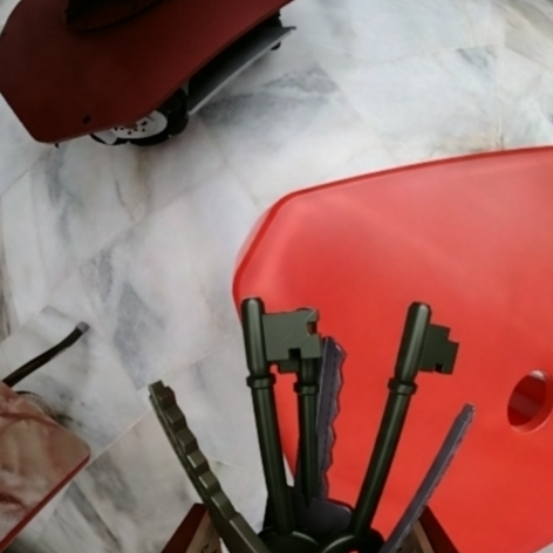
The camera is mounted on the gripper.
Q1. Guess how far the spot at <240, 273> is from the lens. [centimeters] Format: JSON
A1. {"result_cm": 15.3}

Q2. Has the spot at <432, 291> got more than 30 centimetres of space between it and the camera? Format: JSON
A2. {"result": false}

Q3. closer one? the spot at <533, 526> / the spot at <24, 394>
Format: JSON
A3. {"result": "spot at <533, 526>"}

